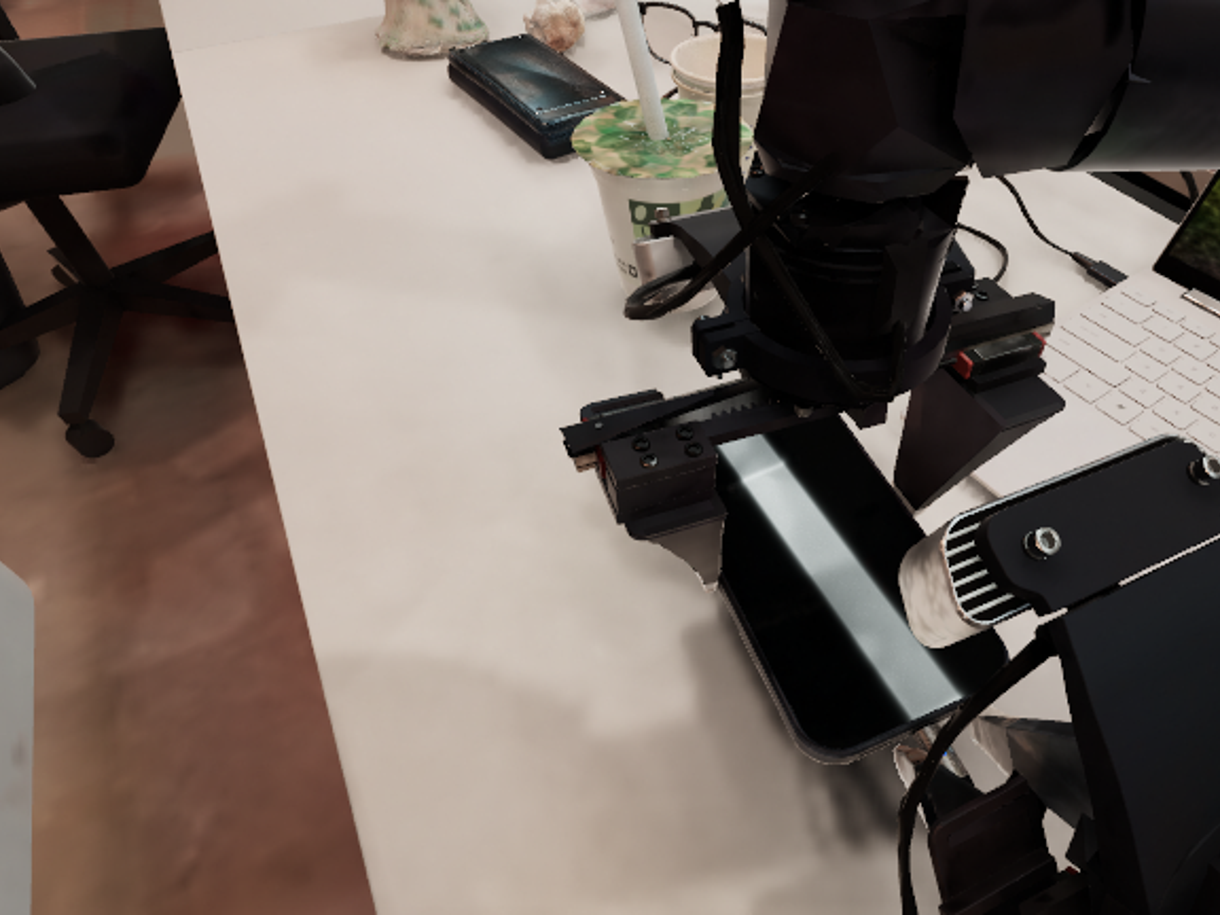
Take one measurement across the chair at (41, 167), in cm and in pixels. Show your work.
Actual size ≈ 82.4 cm
Opposite edges: (5, 12), (109, 450)
Size in the image = √((109 - 5)² + (450 - 12)²) = 450 px
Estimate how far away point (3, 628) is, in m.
0.35
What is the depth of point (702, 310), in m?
0.46
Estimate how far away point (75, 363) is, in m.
1.38
